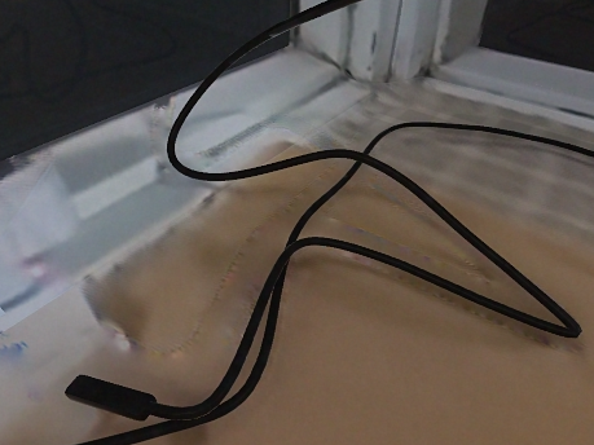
The camera is separated from point x=109, y=393 by 140 millimetres.
In this photo, of point x=352, y=157 and point x=176, y=126, the more distant one is point x=176, y=126.
Between point x=507, y=271 and point x=140, y=431, the one that lies farther from the camera is point x=507, y=271.
Point x=390, y=128 has a depth from the camera of 306 millimetres.
The actual distance between point x=352, y=157 and point x=140, y=431 is close to 136 millimetres.
